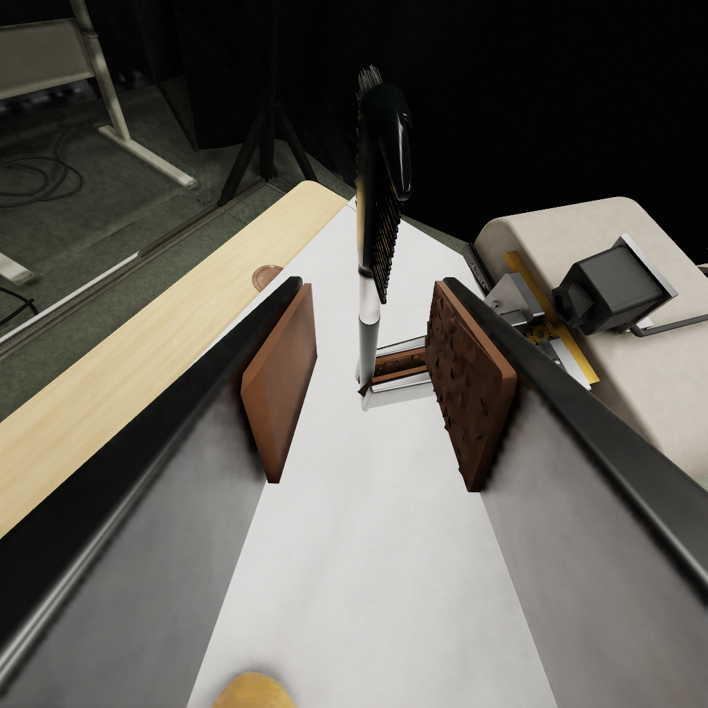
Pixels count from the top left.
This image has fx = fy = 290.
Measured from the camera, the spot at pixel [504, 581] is 29.8 cm away.
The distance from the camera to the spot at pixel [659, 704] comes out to 2.0 cm.
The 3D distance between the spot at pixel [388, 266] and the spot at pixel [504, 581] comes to 38.2 cm.
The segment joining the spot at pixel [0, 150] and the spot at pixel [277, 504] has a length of 188.3 cm.
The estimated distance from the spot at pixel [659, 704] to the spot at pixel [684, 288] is 19.3 cm.
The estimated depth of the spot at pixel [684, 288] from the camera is 14.2 cm.
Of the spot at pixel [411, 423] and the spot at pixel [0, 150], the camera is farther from the spot at pixel [0, 150].
